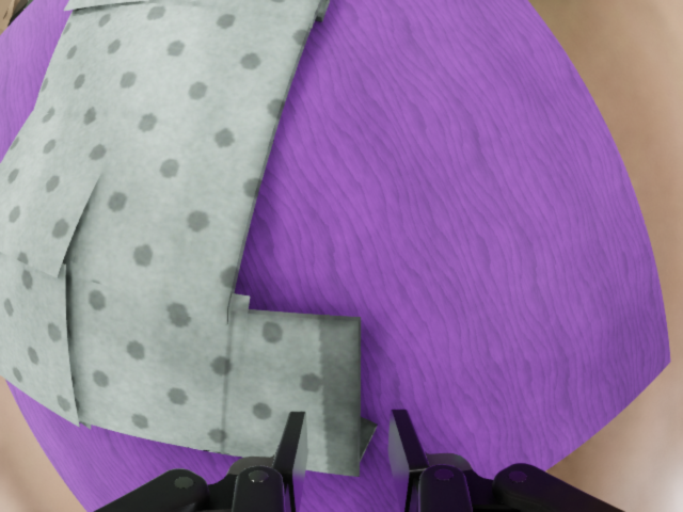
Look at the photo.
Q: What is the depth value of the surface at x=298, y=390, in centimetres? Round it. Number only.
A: 13
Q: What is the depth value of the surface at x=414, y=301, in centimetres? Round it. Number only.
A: 14
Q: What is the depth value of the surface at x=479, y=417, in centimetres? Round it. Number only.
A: 14
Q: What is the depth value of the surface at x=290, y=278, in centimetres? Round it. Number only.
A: 14
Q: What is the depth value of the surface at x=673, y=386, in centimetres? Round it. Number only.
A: 22
